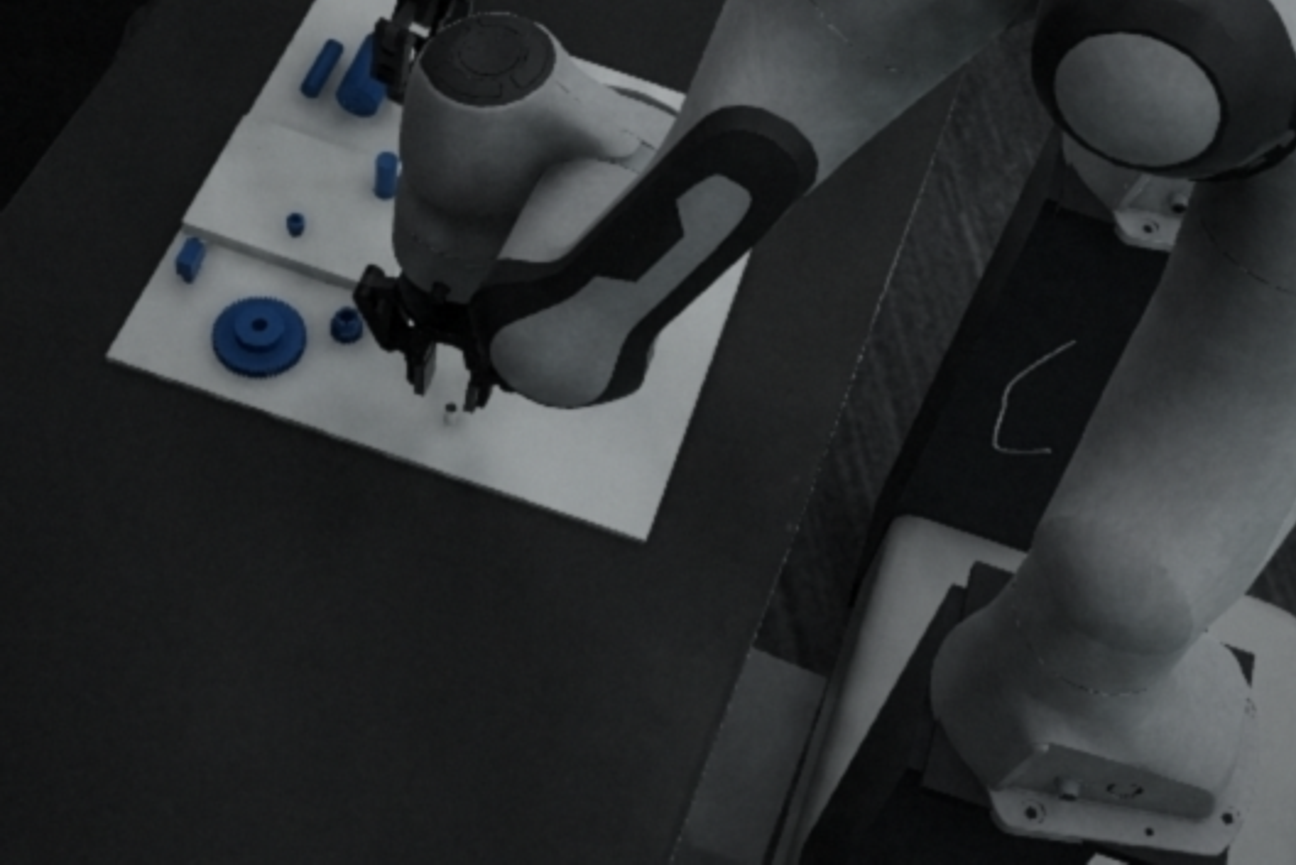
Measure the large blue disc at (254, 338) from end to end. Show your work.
Real size: about 6.3 cm
Endpoints: (210, 338), (306, 338)
Apparent size = 306 - 210 = 96 px
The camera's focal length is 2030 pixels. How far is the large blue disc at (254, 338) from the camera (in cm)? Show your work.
Depth = focal length * real size / apparent size = 2030 * 6.3 / 96 = 133.2 cm
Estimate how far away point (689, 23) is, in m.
1.65
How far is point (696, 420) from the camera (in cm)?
143.3
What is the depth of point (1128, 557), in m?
0.99
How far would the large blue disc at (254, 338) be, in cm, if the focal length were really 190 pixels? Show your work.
Depth = focal length * real size / apparent size = 190 * 6.3 / 96 = 12.5 cm
